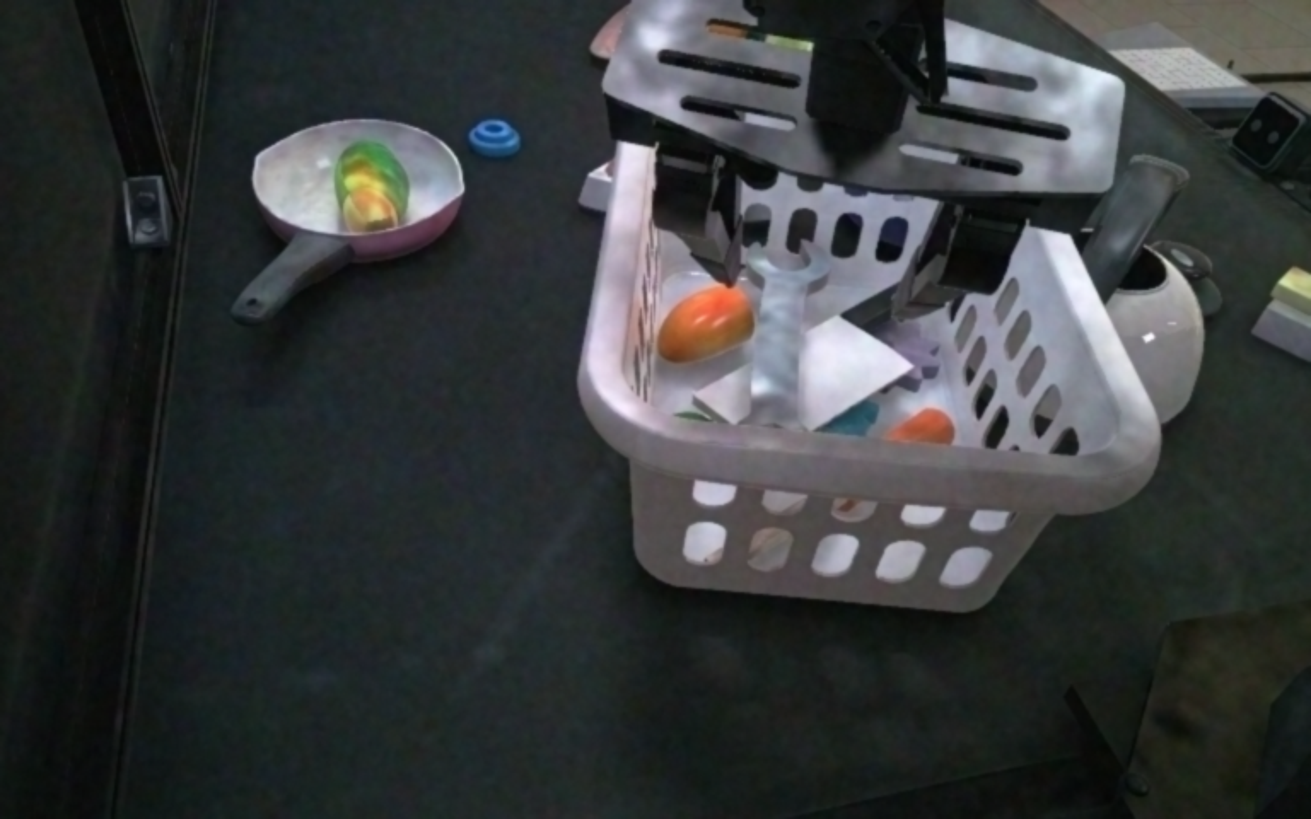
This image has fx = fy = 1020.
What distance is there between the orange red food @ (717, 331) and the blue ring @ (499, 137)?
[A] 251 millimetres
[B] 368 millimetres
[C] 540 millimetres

A

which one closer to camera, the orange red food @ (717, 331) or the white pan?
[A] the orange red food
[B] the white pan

A

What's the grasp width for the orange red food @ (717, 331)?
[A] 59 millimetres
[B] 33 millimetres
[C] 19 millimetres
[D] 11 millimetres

B

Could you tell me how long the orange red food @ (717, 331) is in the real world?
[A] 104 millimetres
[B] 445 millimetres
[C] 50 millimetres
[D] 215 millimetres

C

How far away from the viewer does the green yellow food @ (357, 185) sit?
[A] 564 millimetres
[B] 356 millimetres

A

